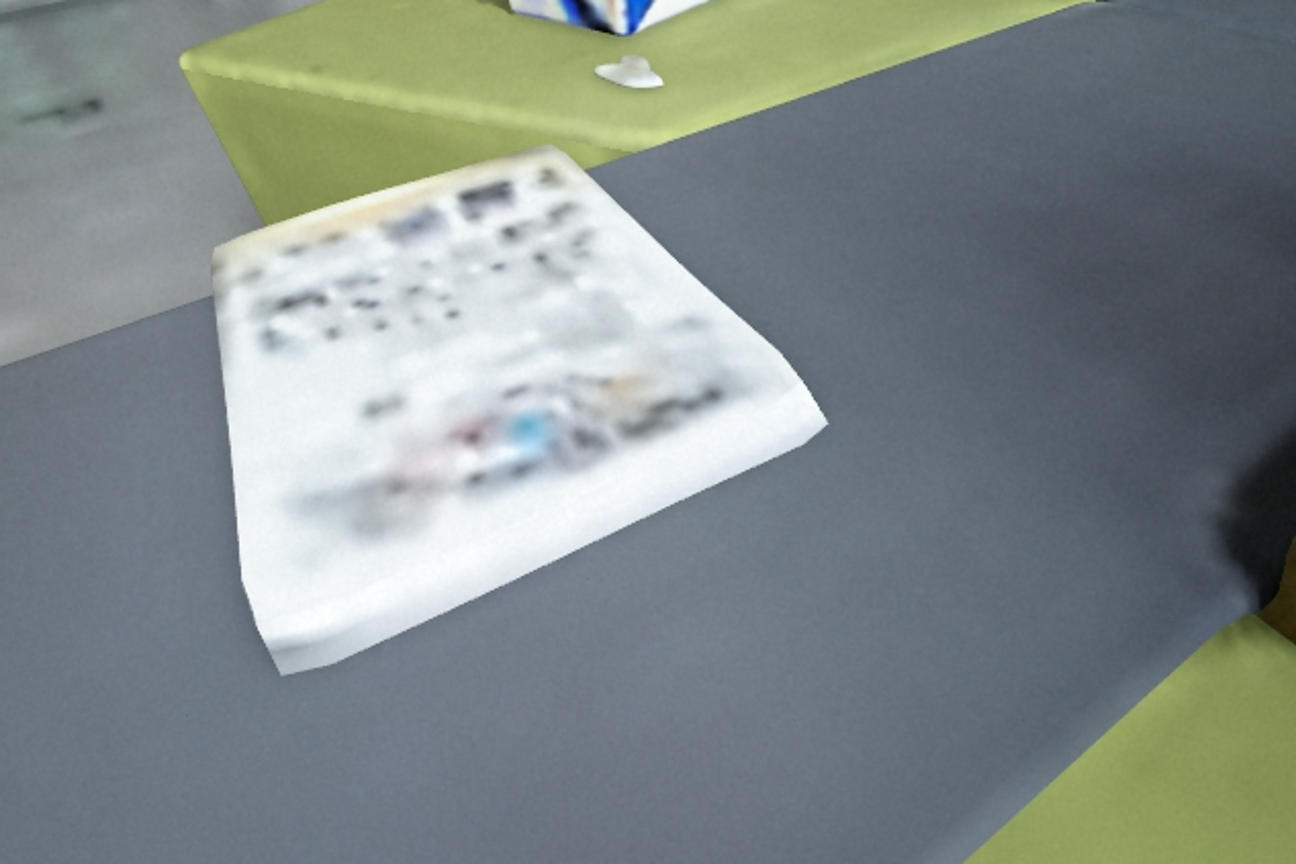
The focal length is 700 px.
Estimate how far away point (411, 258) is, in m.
0.43
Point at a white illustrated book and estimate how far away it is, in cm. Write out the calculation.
Position in the image: (514, 376)
Edge pixels: (233, 474), (682, 265)
Apparent span = √((682 - 233)² + (474 - 265)²) = 495 px
Real span ≈ 24.6 cm
Depth = focal length × real span / apparent span = 700 × 24.6 / 495 = 34.8 cm
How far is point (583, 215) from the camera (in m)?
0.45
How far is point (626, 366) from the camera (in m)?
0.34
